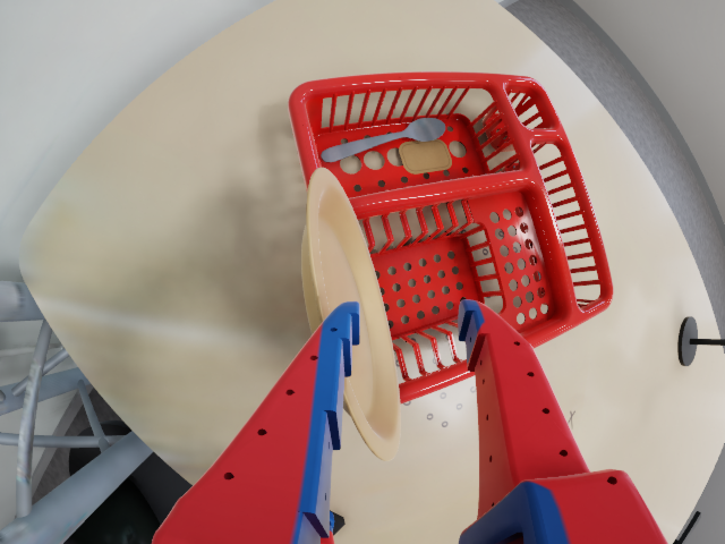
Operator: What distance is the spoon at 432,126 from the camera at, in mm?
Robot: 324mm
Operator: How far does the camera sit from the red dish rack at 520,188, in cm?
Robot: 27.6cm
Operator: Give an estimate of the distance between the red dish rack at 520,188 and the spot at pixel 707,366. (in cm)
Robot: 74.7cm
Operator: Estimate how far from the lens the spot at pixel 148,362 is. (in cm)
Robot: 25.7cm
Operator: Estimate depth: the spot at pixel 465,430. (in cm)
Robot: 30.4cm
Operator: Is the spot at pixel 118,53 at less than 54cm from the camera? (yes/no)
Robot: yes
